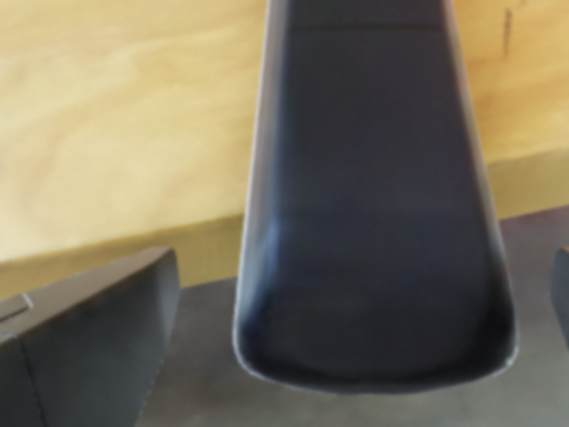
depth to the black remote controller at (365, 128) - 12.2 centimetres
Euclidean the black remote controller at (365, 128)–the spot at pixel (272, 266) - 3.3 centimetres
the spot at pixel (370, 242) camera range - 10.7 centimetres
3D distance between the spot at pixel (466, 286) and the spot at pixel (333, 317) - 2.2 centimetres
